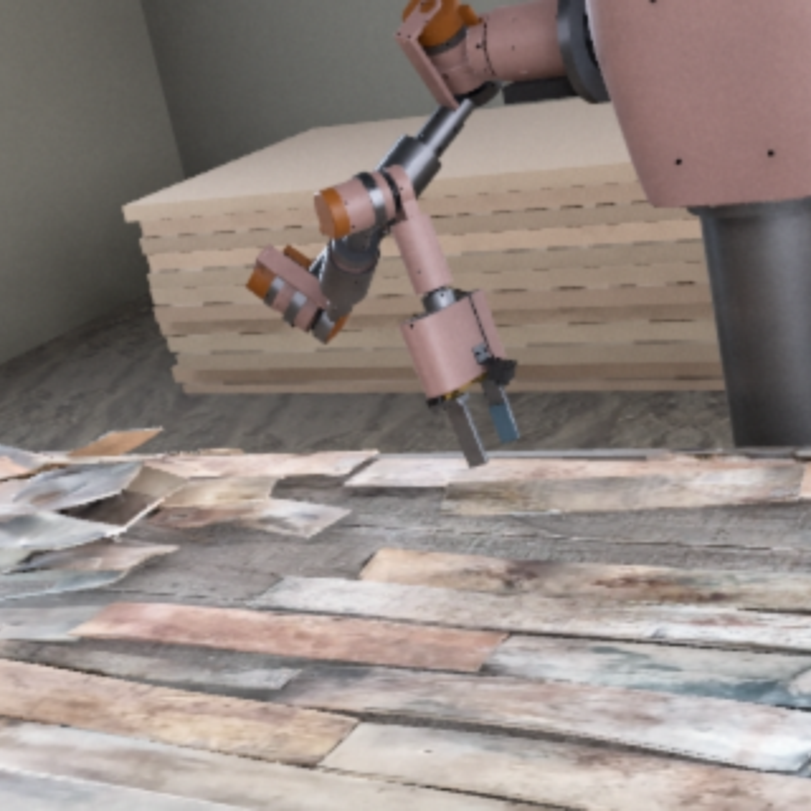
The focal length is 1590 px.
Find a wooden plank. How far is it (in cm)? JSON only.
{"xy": [683, 487], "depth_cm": 175.3}
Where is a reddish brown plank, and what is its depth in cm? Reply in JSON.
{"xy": [330, 637], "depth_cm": 156.9}
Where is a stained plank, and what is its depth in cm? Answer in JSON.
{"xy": [685, 591], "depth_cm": 152.2}
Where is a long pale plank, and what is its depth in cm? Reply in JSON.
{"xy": [599, 622], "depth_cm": 148.8}
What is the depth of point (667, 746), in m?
1.27
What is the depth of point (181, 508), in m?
2.02
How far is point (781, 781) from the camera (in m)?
1.21
